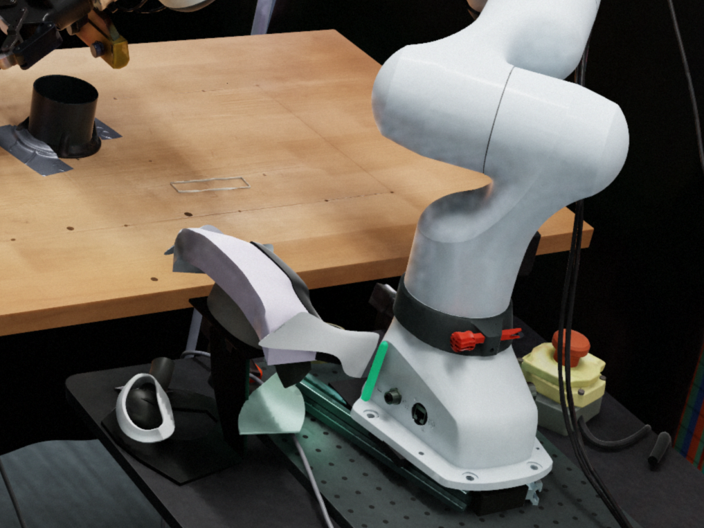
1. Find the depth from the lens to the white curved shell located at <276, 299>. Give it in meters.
2.23m.
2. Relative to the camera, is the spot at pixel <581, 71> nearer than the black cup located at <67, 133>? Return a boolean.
True
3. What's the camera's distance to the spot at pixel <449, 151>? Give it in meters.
2.28m.
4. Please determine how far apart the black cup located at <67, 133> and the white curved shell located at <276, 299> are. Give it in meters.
0.68m.
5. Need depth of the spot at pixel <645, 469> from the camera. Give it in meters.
2.52m.
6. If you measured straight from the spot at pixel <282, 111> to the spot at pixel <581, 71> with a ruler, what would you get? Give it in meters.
0.74m.
